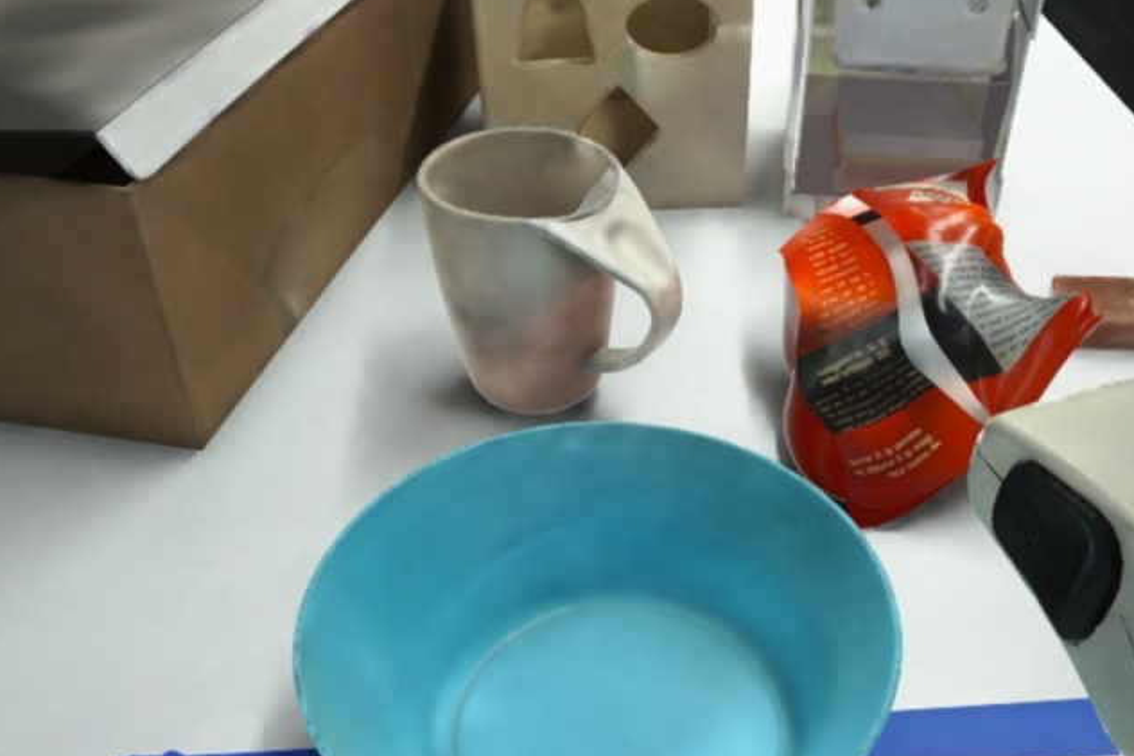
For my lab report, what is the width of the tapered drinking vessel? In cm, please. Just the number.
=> 9.3
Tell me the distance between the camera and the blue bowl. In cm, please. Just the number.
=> 44.4
